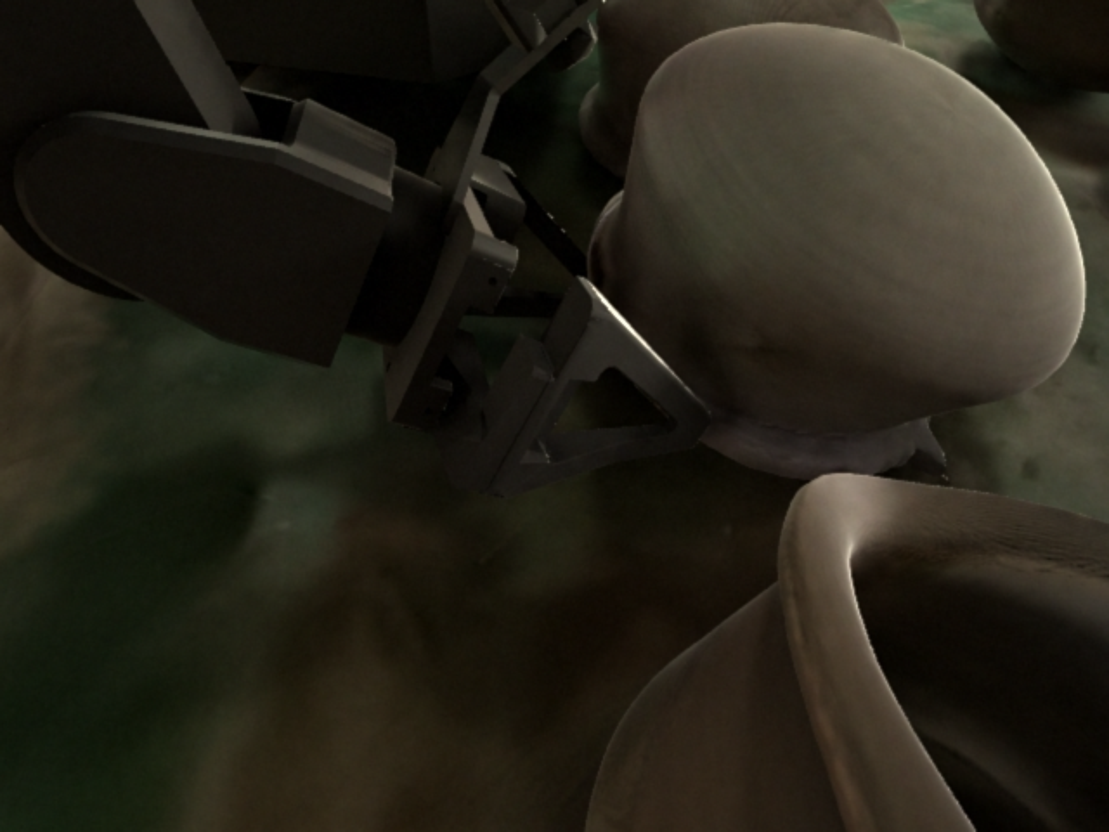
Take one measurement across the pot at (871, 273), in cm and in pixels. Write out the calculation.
Actual span ≈ 15.9 cm
Endpoints: (625, 182), (1072, 347)
Span in the image = √((1072 − 625)² + (347 − 182)²) = 476 px
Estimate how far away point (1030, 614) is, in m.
0.18
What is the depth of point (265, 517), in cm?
23.8
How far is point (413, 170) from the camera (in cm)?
39.5
